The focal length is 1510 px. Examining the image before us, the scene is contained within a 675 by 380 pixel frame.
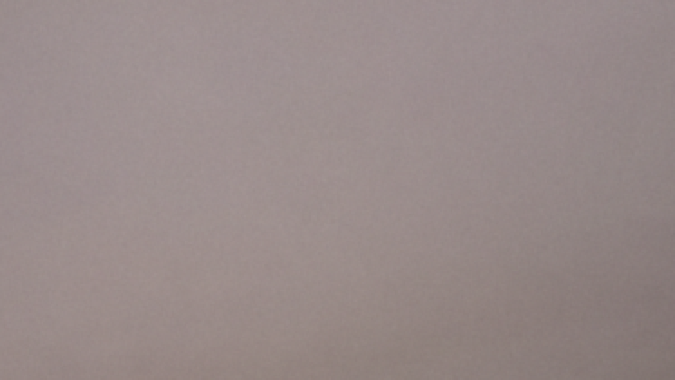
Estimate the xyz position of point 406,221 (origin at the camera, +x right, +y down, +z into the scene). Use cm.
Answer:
(2.6, 1.2, 56.0)

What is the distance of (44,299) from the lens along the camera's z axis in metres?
0.555

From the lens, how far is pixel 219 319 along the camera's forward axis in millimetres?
570

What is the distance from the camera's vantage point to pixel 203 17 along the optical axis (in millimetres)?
509

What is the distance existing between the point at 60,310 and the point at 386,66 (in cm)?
15.0

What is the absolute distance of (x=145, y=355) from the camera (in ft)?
1.880

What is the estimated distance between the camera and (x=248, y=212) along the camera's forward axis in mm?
549

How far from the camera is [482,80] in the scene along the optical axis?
0.536 m

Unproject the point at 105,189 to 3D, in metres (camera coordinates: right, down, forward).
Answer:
(-0.081, 0.000, 0.536)

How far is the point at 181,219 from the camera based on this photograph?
0.546 meters

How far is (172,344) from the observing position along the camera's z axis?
0.572 m

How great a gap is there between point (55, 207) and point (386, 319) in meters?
0.133

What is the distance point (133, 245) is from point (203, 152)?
45 millimetres

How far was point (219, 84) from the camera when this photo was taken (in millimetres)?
522

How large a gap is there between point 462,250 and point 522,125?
0.056 m

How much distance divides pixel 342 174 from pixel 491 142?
0.055m

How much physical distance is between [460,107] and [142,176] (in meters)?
0.116

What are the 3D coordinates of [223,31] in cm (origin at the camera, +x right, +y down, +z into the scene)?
(-3.8, -5.3, 51.3)
